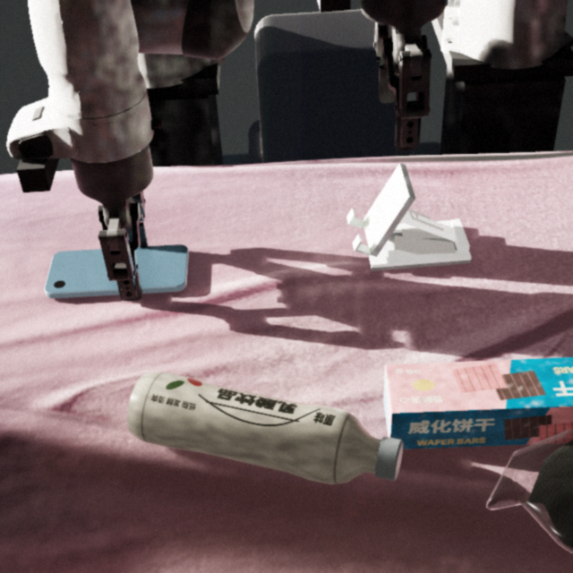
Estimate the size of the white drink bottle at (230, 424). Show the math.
Real span ~ 20.7 cm
Edges: (129, 403), (376, 455)
Apparent span = sqrt((376 - 129)**2 + (455 - 403)**2) = 252 px
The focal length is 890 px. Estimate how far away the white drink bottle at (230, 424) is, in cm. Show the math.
Distance from the camera = focal length * real span / apparent span = 890 * 20.7 / 252 = 73.1 cm
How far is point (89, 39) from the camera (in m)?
0.73
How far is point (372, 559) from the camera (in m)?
0.68
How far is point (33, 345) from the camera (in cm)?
87.5
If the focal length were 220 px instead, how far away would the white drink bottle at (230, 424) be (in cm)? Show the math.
Distance from the camera = focal length * real span / apparent span = 220 * 20.7 / 252 = 18.1 cm
